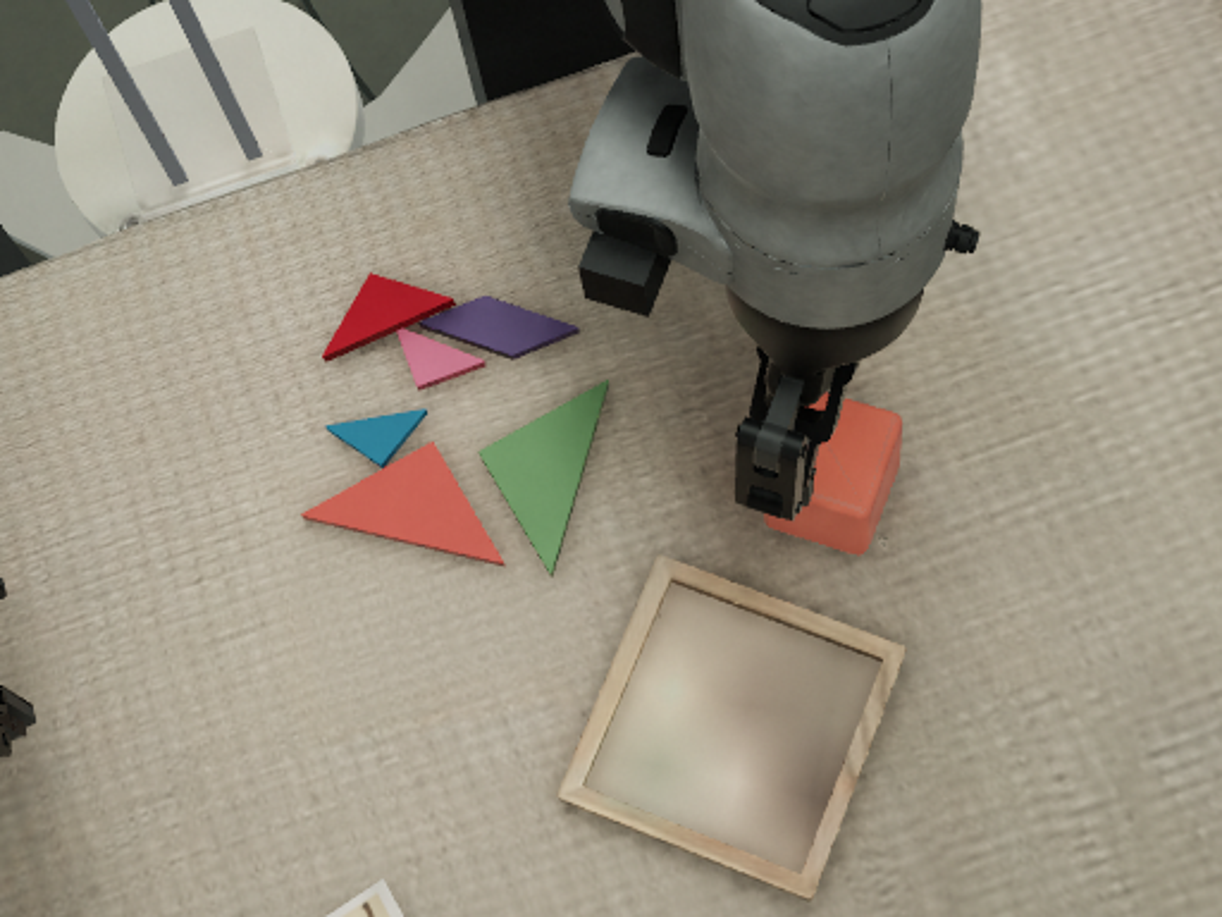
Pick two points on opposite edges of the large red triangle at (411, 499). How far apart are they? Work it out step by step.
Physical size ≈ 4.9 cm
Opposite edges: (402, 541), (425, 444)
Size in the image = √((425 - 402)² + (541 - 444)²) = 100 px
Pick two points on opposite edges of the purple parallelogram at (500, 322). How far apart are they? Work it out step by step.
Physical size ≈ 2.7 cm
Opposite edges: (490, 352), (507, 303)
Size in the image = √((507 - 490)² + (352 - 303)²) = 52 px
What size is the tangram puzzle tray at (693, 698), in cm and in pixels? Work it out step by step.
Physical size ≈ 12.1 cm
Opposite edges: (606, 677), (859, 775)
Size in the image = √((859 - 606)² + (775 - 677)²) = 271 px
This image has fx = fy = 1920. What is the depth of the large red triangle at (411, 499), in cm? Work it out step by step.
Depth = focal length × physical size / size in the image = 1920 × 4.9 / 100 = 94.1 cm
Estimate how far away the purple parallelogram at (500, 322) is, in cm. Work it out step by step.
Depth = focal length × physical size / size in the image = 1920 × 2.7 / 52 = 99.7 cm
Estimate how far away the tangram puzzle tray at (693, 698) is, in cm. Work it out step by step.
Depth = focal length × physical size / size in the image = 1920 × 12.1 / 271 = 85.7 cm
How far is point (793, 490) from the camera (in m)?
0.733
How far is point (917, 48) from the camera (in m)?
0.524
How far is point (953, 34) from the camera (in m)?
0.530
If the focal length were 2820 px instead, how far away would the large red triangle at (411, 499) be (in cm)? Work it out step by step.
Depth = focal length × physical size / size in the image = 2820 × 4.9 / 100 = 138.2 cm
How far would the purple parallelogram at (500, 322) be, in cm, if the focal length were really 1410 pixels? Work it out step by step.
Depth = focal length × physical size / size in the image = 1410 × 2.7 / 52 = 73.2 cm
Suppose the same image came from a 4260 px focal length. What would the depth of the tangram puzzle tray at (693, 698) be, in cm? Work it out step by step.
Depth = focal length × physical size / size in the image = 4260 × 12.1 / 271 = 190.2 cm
